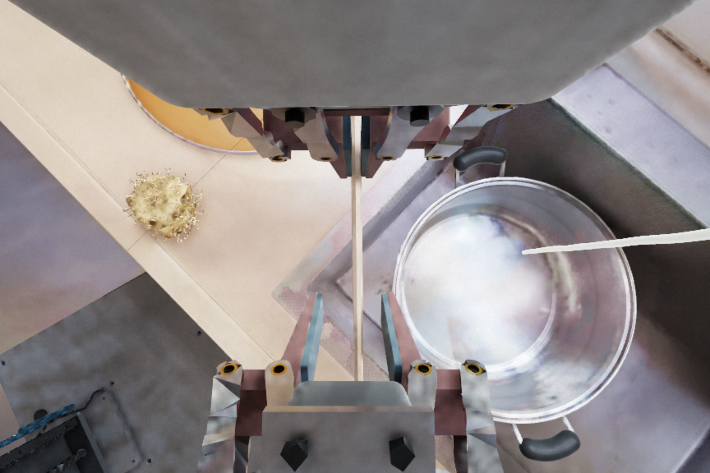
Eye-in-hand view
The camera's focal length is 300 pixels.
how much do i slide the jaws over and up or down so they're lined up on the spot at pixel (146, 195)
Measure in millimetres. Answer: left by 204 millimetres and up by 43 millimetres
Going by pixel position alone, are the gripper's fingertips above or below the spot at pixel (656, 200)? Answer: below
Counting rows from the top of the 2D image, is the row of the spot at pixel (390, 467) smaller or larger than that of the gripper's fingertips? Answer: larger
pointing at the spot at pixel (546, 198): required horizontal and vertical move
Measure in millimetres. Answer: right by 275 millimetres and up by 15 millimetres
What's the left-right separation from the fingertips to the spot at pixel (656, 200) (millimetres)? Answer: right by 344 millimetres
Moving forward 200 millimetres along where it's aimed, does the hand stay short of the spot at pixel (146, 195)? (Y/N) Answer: N
